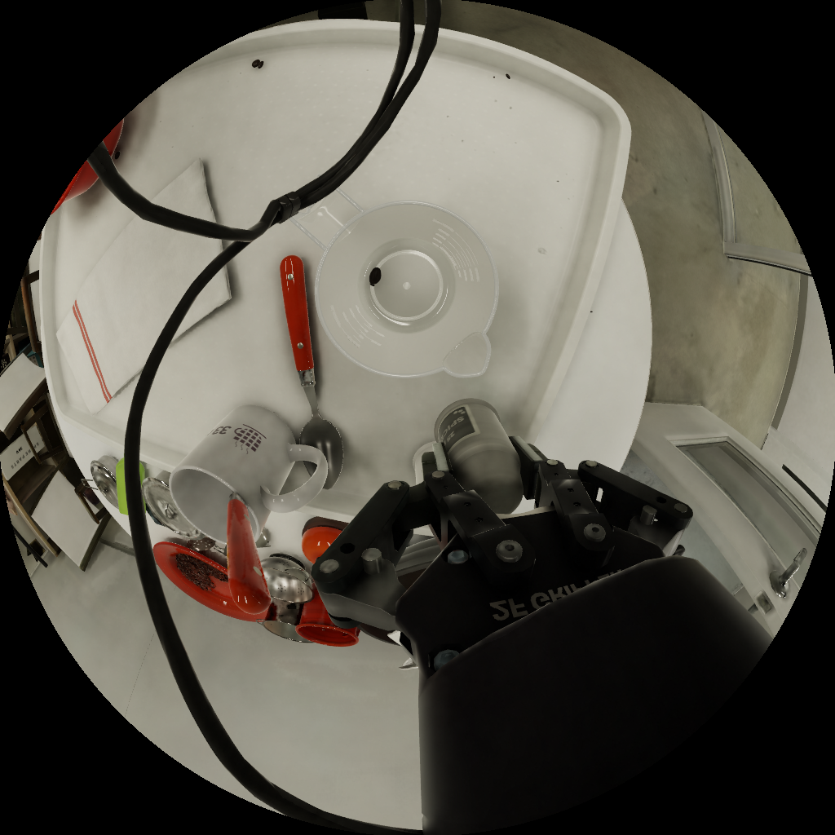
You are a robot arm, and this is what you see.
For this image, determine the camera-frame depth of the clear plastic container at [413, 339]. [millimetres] Approximately 186 mm.
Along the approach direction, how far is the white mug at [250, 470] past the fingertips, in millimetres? Approximately 6 mm.
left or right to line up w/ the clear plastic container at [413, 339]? Left.
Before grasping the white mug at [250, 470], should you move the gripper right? No.
